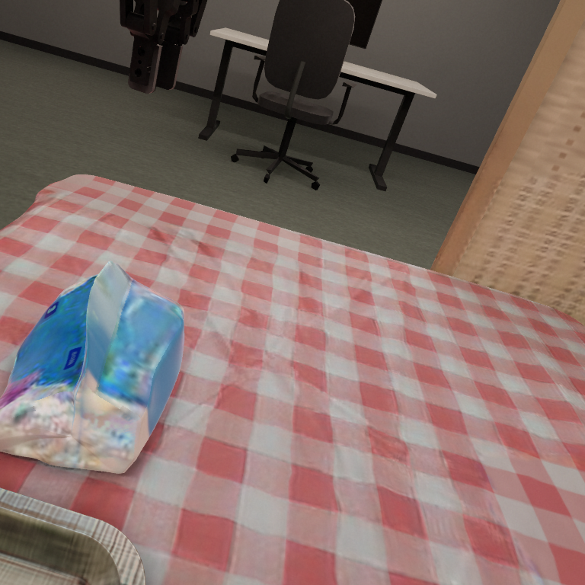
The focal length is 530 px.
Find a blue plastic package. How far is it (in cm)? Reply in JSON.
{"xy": [92, 334], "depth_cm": 30.5}
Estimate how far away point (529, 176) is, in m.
0.70
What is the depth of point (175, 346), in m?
0.36
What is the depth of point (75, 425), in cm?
30.3
